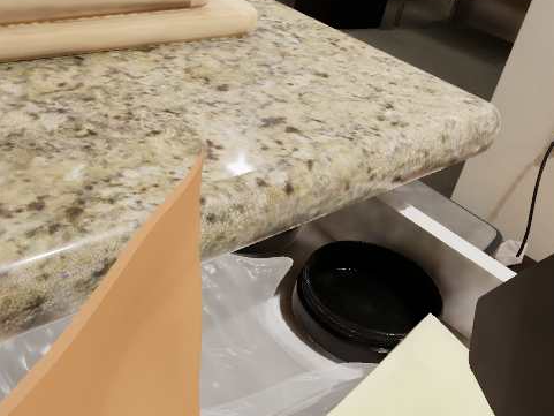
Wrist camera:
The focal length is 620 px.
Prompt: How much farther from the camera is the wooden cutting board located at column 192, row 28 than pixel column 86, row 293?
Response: roughly 17.9 cm

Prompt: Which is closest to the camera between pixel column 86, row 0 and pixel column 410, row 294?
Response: pixel column 86, row 0

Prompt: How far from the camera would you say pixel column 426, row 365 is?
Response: roughly 32.5 cm

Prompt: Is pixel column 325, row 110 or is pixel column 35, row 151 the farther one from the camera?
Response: pixel column 325, row 110

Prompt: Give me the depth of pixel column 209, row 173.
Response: roughly 28.5 cm

